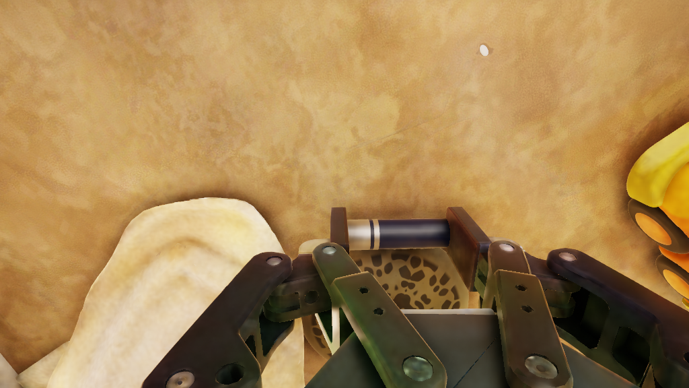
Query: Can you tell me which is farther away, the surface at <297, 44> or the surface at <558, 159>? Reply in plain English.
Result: I think the surface at <558, 159>.
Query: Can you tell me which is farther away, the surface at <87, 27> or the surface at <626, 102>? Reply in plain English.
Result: I think the surface at <626, 102>.
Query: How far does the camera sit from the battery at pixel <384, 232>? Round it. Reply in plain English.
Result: 16 cm.
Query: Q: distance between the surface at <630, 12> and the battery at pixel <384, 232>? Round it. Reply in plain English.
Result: That's roughly 14 cm.
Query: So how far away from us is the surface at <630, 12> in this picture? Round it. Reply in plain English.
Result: That's 15 cm.
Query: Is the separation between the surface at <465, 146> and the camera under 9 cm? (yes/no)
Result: No
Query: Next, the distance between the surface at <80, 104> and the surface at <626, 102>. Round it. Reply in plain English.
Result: It comes to 25 cm.
